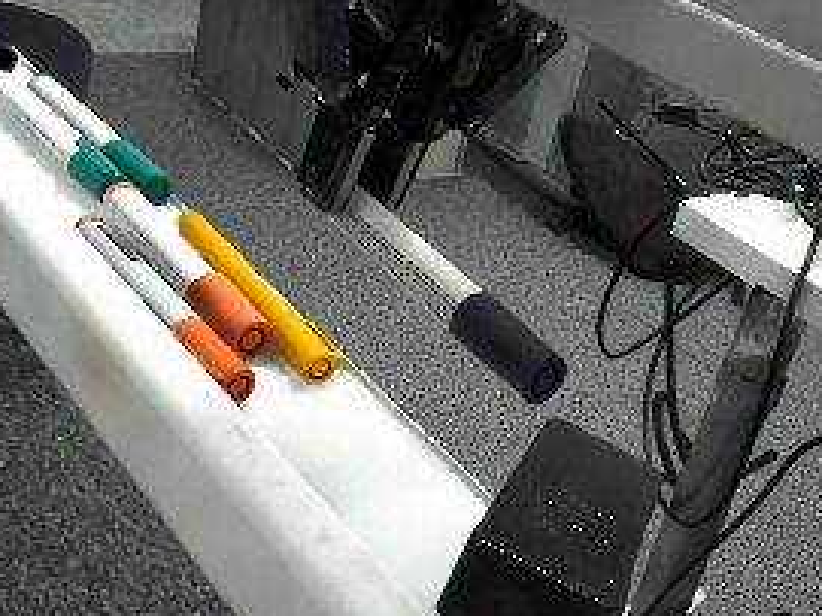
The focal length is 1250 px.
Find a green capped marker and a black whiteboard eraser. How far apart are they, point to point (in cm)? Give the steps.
Green capped marker: at (22, 98), depth ≈ 67.2 cm
Black whiteboard eraser: at (577, 499), depth ≈ 42.3 cm
Gap across the image ≈ 32.5 cm
Depth gap = 67.2 − 42.3 = 24.9 cm
Straight-line distance = √(gap across the image² + depth gap²) = √(32.5² + 24.9²) = 40.9 cm
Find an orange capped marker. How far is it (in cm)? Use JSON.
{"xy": [144, 229], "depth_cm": 57.2}
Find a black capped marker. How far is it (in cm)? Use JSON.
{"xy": [392, 247], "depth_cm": 45.0}
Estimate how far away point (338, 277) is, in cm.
225.7
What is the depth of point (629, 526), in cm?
42.0
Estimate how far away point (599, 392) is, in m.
2.108
